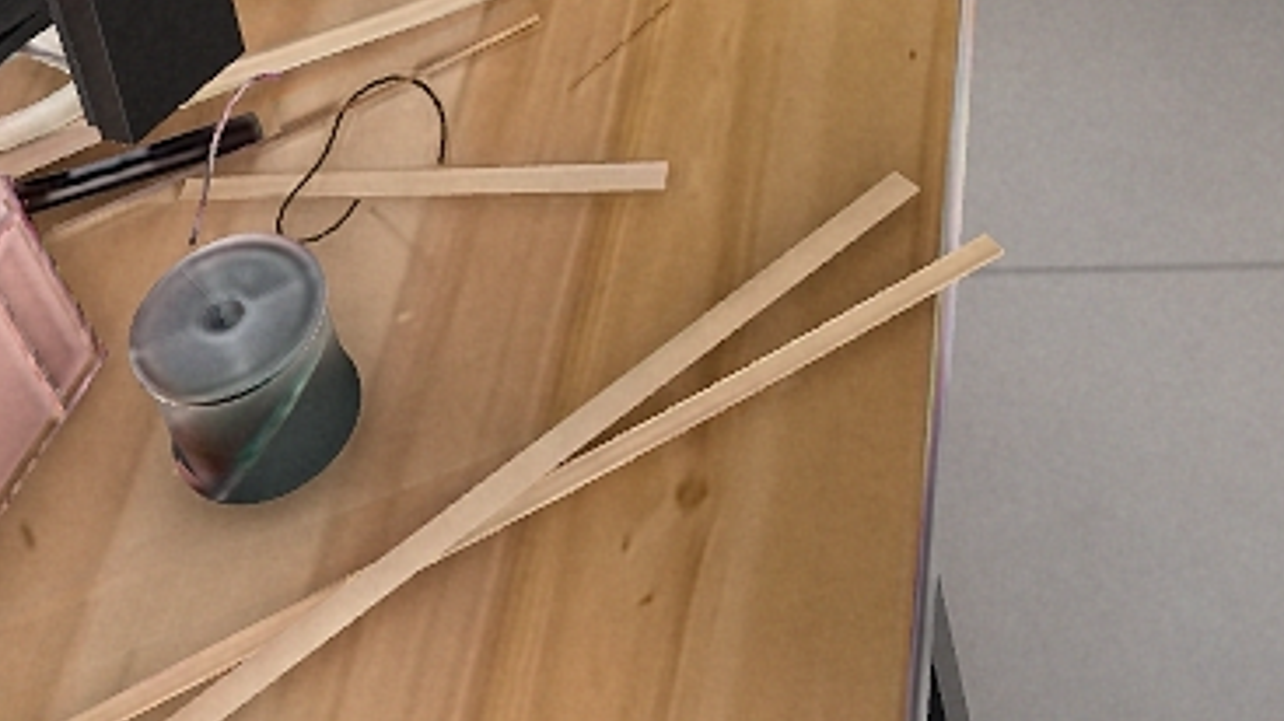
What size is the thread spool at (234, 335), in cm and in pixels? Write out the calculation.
Real span: about 6.0 cm
Edge pixels: (196, 252), (303, 485)
Span in pixels = sqrt((303 - 196)^2 + (485 - 252)^2) = 256 px
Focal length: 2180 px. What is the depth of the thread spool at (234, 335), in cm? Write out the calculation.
Distance from the camera = focal length * real span / span in pixels = 2180 * 6.0 / 256 = 51.1 cm
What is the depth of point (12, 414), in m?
0.529
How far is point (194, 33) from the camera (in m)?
0.331
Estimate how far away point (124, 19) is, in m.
0.317
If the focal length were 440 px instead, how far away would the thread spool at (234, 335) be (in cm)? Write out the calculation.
Distance from the camera = focal length * real span / span in pixels = 440 * 6.0 / 256 = 10.3 cm
